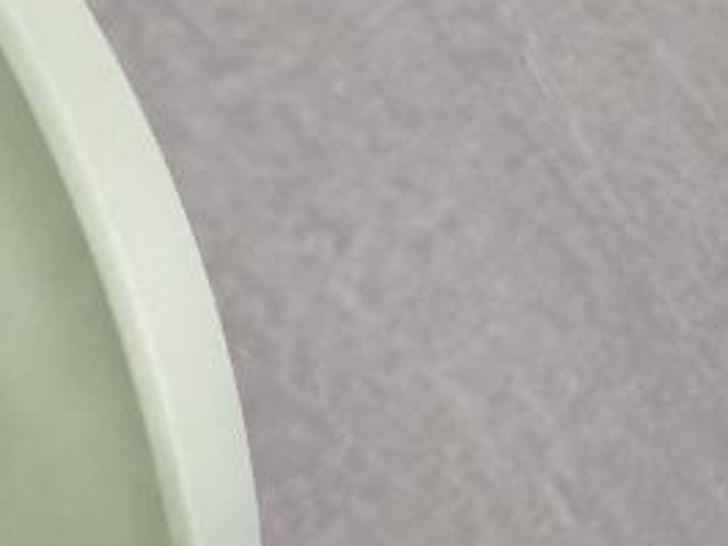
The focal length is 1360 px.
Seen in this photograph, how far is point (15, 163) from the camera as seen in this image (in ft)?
0.483

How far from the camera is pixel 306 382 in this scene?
0.972ft

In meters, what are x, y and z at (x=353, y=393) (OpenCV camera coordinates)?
(-0.003, 0.026, 0.298)

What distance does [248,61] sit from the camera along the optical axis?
322 millimetres

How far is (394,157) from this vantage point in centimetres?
32.3

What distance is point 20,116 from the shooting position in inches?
5.70

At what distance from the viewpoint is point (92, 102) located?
0.361 ft

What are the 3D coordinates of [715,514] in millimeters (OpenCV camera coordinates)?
(78, 54, 309)

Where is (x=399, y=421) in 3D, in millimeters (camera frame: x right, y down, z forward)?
(8, 32, 298)

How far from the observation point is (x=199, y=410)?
0.112 m

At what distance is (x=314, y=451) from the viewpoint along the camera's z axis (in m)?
0.291

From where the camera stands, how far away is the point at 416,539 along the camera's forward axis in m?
0.290
